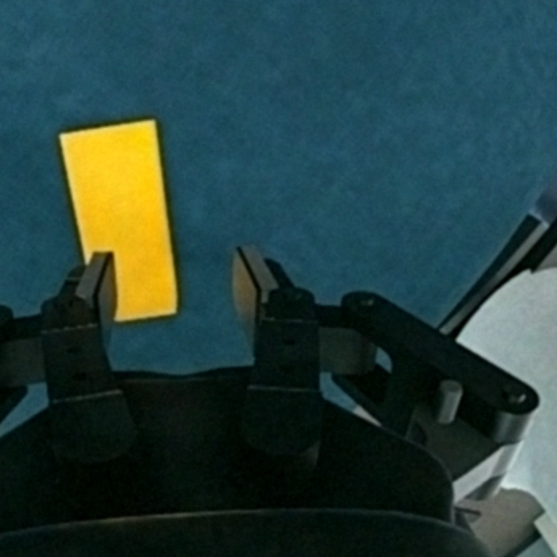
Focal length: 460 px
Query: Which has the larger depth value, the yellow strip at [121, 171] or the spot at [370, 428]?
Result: The yellow strip at [121, 171]
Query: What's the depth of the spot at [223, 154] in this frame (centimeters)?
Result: 21.2 cm
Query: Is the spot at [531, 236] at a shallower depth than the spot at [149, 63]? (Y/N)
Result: N
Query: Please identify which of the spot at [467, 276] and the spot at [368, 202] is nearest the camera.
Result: The spot at [368, 202]
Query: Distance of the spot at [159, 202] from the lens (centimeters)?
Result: 21.2 cm
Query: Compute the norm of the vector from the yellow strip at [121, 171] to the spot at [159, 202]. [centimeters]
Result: 2.3 cm
